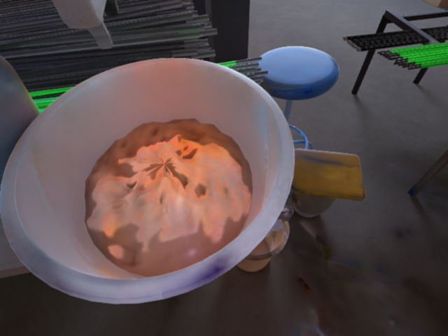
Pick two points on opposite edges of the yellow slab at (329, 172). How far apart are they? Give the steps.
Real span ≈ 25.5 cm
Edges: (326, 211), (332, 151)
Span in the image = √((332 − 326)² + (211 − 151)²) = 60 px
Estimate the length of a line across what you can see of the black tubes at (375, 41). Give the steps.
Real span ≈ 36.1 cm
Edges: (348, 44), (424, 36)
Span in the image = √((424 − 348)² + (44 − 36)²) = 76 px
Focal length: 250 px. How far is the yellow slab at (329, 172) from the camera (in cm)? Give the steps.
Distance = focal length × real span / span in the image = 250 × 25.5 / 60 = 106.2 cm
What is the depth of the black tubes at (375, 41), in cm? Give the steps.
Distance = focal length × real span / span in the image = 250 × 36.1 / 76 = 118.8 cm
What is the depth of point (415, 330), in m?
0.896
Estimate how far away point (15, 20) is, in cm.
58.8
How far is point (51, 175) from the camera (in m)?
0.245
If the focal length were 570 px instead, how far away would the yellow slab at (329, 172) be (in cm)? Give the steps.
Distance = focal length × real span / span in the image = 570 × 25.5 / 60 = 242.2 cm
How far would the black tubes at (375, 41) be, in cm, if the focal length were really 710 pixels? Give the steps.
Distance = focal length × real span / span in the image = 710 × 36.1 / 76 = 337.2 cm
